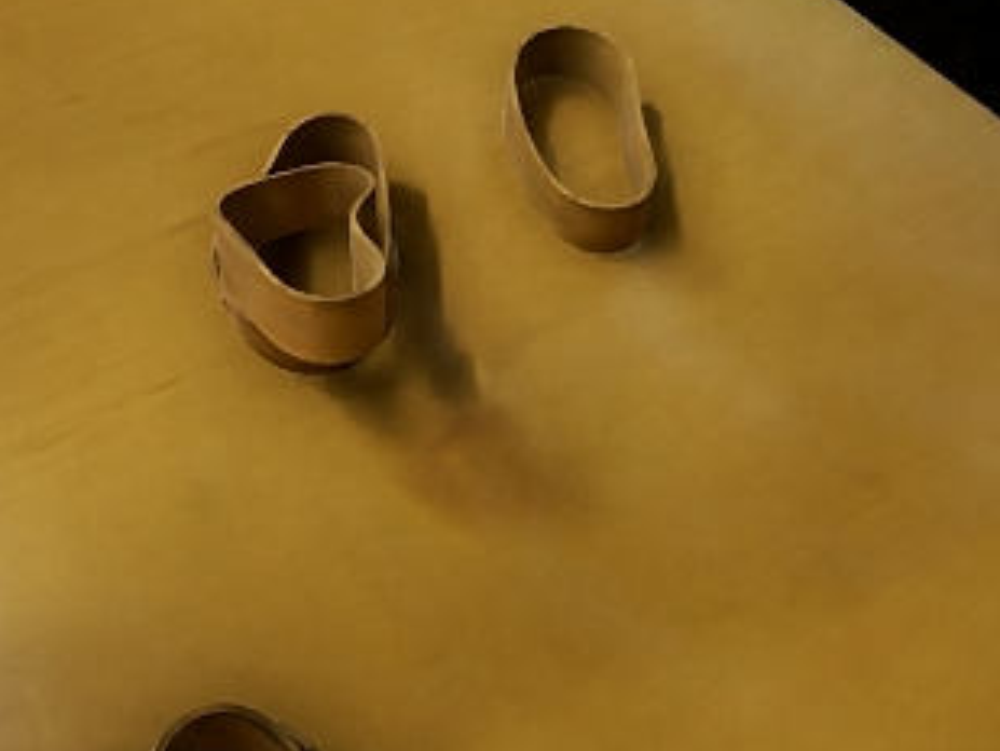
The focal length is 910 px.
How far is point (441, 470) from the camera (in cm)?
14.6
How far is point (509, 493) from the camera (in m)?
0.14
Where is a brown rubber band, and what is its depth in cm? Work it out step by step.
Position in the image: (558, 208)
Opposite edges: (508, 154), (643, 125)
Size in pixels = √((643 - 508)² + (154 - 125)²) = 138 px
Real size ≈ 2.6 cm
Depth = focal length · real size / size in pixels = 910 · 2.6 / 138 = 17.1 cm
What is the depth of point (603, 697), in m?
0.13
